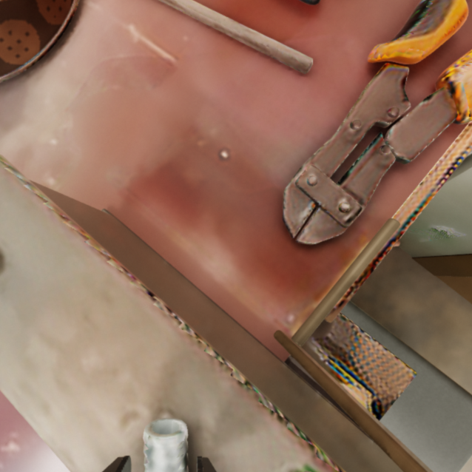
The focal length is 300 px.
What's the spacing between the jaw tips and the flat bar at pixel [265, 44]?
~20.2 centimeters
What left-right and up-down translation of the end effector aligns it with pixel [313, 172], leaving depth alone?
right 7.1 centimeters; up 9.3 centimeters
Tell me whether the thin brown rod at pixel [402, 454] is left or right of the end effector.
right
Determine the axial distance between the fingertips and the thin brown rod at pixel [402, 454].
~0.5 centimeters
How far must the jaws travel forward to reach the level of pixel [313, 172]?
~8.5 centimeters
